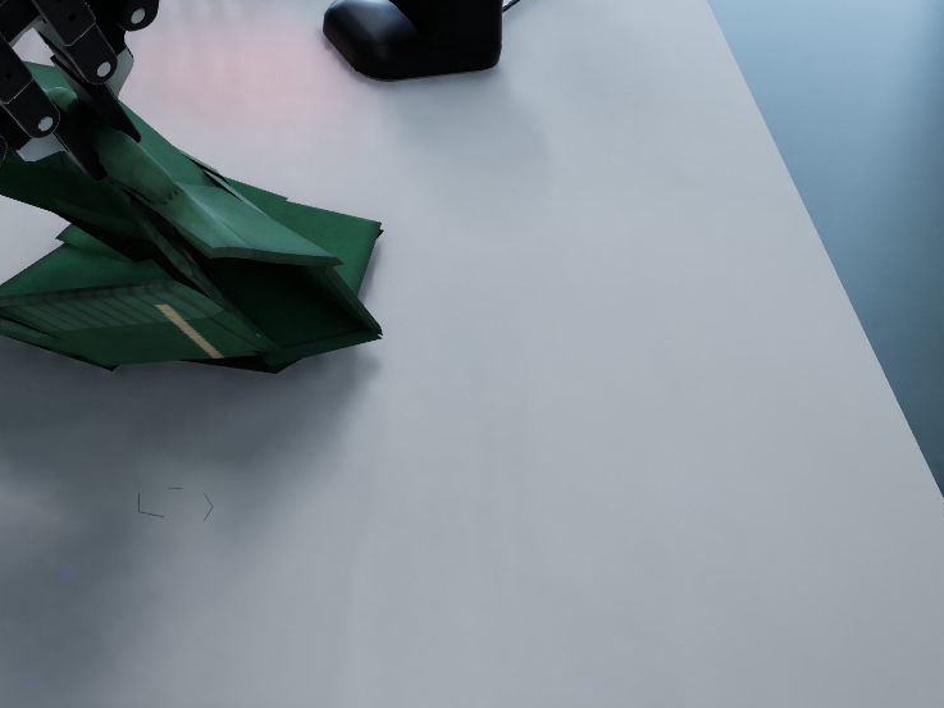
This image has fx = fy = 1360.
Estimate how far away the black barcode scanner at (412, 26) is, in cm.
83.6
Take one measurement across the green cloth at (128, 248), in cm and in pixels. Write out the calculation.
True size ≈ 9.4 cm
Opposite edges: (90, 363), (165, 139)
Apparent size = √((165 − 90)² + (363 − 139)²) = 236 px
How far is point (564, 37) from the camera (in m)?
0.889
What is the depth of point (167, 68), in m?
0.805
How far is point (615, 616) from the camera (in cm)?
50.8
